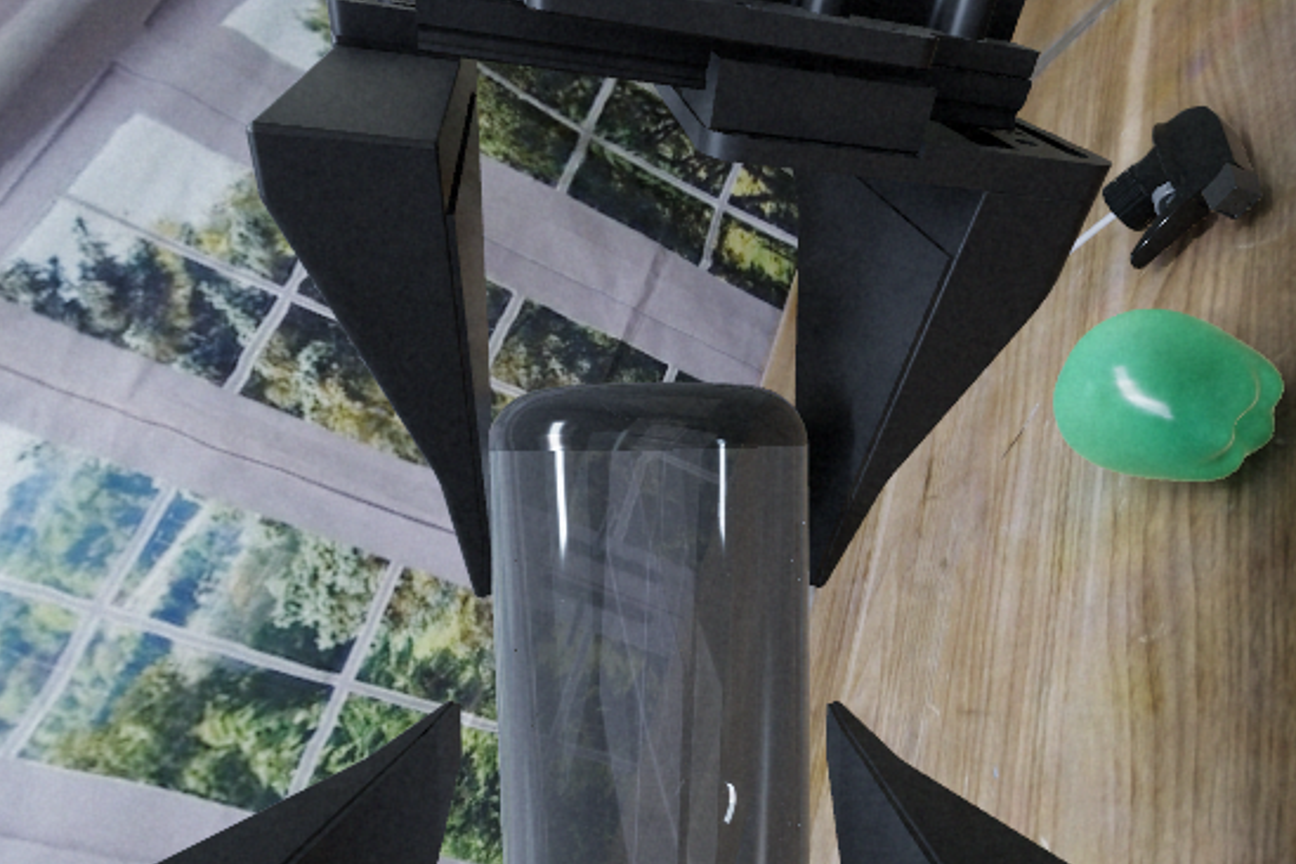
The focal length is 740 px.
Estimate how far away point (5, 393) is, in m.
0.624
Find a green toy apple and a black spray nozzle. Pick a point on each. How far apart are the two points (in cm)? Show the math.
Green toy apple: at (1136, 388), depth ≈ 28.2 cm
Black spray nozzle: at (1150, 192), depth ≈ 38.0 cm
Gap across the image ≈ 13.2 cm
Depth gap = 38.0 - 28.2 = 9.8 cm
Distance = sqrt(gap across the image^2 + depth gap^2) = sqrt(13.2^2 + 9.8^2) = 16.4 cm
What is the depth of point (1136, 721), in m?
0.291
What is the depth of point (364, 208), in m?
0.089
